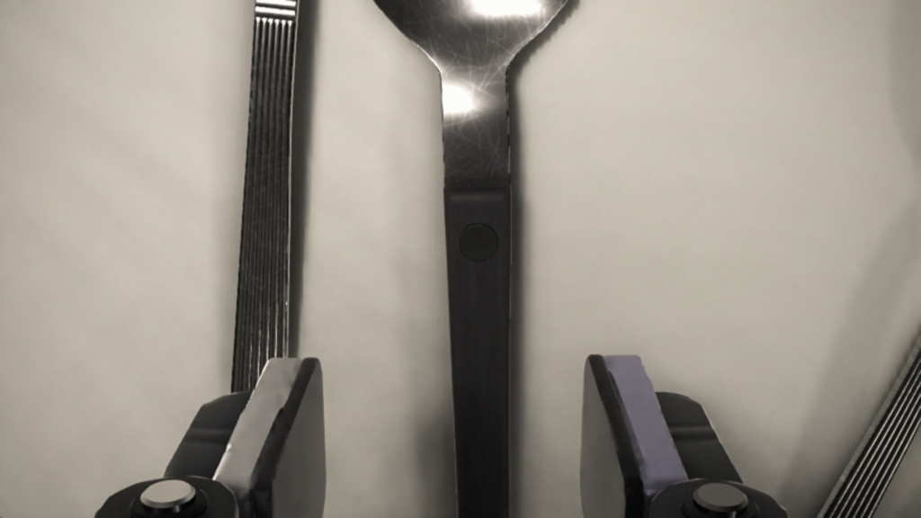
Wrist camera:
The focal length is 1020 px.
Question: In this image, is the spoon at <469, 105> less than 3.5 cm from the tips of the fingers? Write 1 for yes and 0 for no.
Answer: 0

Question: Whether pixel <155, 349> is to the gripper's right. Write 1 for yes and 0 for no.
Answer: 0

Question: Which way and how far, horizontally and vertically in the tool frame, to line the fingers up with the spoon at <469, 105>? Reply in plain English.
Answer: The in-plane displacement from the gripper axis to the spoon at <469, 105> amounts to 0.3 cm to the right and 3.6 cm up.

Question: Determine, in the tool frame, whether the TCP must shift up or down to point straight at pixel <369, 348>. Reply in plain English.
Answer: In gripper coordinates, pointing straight at pixel <369, 348> requires the gripper to move down.

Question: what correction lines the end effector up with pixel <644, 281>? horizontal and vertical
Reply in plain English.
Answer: 3.6 cm to the right and 0.2 cm up, roughly.

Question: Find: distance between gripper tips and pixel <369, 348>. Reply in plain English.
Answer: I'd put it at 6.3 cm.

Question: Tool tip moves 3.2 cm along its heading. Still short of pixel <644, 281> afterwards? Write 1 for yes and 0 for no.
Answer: 1

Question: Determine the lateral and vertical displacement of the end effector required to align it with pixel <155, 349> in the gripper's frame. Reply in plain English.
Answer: The in-plane displacement from the gripper axis to pixel <155, 349> amounts to 5.8 cm to the left and 1.2 cm down.

